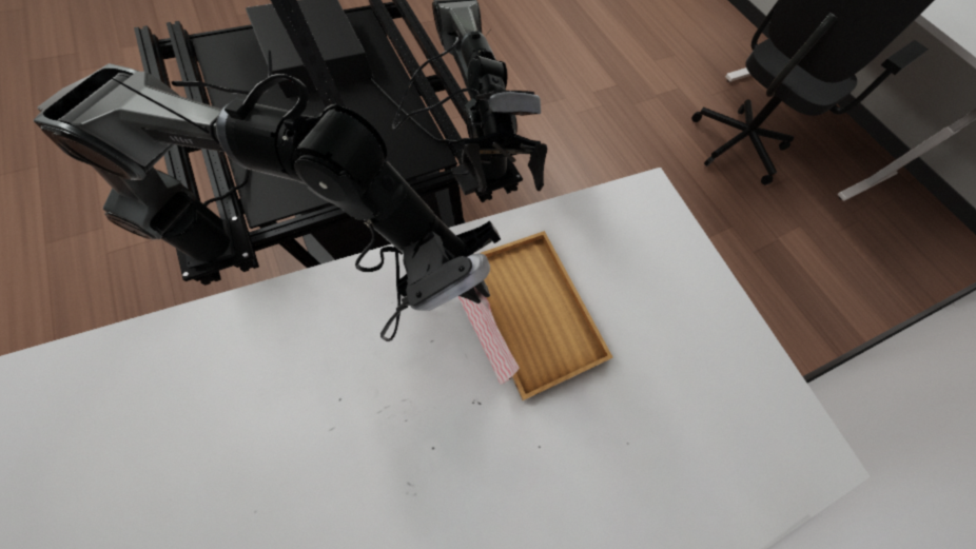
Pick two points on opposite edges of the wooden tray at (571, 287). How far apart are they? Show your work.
Physical size: about 30.5 cm
Endpoints: (543, 235), (609, 357)
Size in the image = sqrt((609 - 543)^2 + (357 - 235)^2) = 139 px
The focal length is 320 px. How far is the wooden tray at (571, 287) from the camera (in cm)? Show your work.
Distance from the camera = focal length * physical size / size in the image = 320 * 30.5 / 139 = 70.2 cm
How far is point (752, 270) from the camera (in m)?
1.710
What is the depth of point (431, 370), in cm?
62.0
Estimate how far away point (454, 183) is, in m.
0.837
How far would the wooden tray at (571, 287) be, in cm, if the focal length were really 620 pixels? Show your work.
Distance from the camera = focal length * physical size / size in the image = 620 * 30.5 / 139 = 136.0 cm
